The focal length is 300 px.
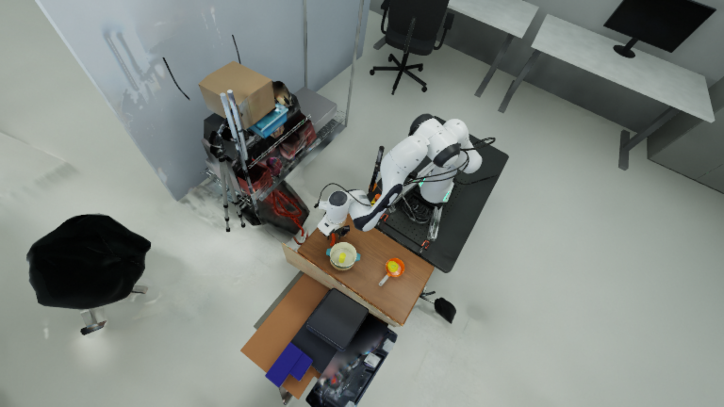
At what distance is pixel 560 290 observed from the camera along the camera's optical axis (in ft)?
7.060

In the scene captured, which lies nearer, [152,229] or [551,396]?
[551,396]

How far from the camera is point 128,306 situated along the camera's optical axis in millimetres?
1702

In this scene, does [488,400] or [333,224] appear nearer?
[333,224]

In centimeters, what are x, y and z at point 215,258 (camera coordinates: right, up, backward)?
(-94.5, -35.6, -192.1)

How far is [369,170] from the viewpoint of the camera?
2.504 m

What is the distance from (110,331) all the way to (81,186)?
108.4 cm

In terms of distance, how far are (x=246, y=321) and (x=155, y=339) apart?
1.558 ft

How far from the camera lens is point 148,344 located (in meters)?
1.619

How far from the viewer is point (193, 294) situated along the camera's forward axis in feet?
5.862

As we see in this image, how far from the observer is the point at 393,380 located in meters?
1.694

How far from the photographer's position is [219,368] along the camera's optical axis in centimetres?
160.5

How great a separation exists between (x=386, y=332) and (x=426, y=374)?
63.7cm

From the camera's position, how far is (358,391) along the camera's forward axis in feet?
3.927

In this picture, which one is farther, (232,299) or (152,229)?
(152,229)

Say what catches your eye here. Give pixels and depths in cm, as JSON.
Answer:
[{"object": "white pot", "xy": [350, 263], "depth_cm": 138.6}, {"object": "cardboard panel", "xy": [297, 260], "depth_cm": 132.0}, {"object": "black box", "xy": [341, 323], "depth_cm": 125.9}, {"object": "blue plastic tray", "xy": [270, 123], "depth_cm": 156.7}]

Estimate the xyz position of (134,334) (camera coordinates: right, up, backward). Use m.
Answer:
(-1.248, -0.721, -1.633)

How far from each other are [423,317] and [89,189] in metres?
2.424
